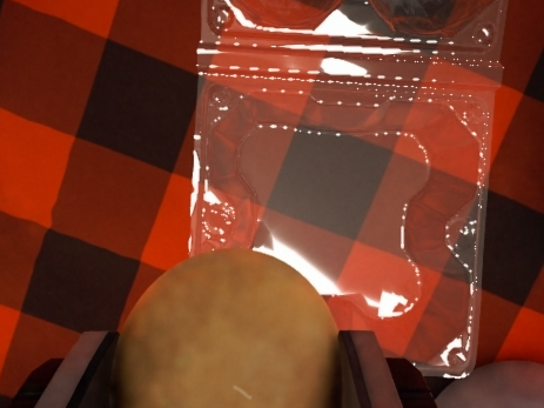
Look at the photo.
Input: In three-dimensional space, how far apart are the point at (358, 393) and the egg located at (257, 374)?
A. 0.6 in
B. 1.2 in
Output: A. 0.6 in
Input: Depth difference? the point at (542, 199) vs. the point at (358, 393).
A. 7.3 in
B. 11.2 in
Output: A. 7.3 in
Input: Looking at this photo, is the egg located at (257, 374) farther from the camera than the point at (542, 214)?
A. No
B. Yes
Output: A. No
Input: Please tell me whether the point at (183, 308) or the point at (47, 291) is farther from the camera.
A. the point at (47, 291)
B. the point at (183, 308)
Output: A. the point at (47, 291)
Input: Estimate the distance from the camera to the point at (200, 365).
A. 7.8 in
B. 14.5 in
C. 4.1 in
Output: C. 4.1 in
